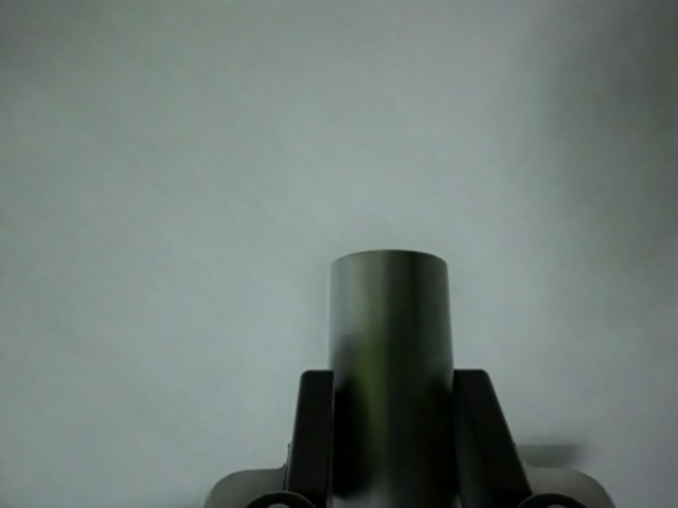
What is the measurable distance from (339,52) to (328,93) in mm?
13

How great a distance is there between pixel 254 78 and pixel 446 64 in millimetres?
58

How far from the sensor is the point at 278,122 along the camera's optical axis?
0.672 feet

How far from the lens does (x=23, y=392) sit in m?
0.193

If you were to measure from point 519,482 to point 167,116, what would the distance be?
0.143m

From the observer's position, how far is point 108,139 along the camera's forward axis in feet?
0.650

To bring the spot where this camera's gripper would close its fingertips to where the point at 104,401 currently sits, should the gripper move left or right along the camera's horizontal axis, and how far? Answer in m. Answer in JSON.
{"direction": "left", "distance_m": 0.077}

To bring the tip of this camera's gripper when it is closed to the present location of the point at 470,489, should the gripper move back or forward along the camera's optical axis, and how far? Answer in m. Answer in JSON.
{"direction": "back", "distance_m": 0.020}

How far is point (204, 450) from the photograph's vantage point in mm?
199

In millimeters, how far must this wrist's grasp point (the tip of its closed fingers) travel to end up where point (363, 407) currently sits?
10

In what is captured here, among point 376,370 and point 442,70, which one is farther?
point 442,70

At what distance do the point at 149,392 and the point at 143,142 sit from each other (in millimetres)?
71

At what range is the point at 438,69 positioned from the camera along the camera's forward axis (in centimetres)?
21.2

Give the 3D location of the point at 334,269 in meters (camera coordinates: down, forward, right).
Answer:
(0.003, 0.150, -0.001)

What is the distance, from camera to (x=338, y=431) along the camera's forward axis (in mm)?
138

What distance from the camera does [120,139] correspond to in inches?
7.82

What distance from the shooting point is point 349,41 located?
0.209 metres

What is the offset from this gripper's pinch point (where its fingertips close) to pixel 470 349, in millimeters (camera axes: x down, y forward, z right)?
(-3, 68, 29)

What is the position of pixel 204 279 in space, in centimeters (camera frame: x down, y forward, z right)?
(0.7, 20.1, -3.9)

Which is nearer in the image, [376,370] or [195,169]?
[376,370]

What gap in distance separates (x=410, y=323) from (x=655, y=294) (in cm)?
11.7

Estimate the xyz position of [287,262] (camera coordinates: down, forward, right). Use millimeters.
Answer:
(3, 204, -15)

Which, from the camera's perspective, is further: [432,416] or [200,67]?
[200,67]

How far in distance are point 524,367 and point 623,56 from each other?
103 millimetres

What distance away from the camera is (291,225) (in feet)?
0.671
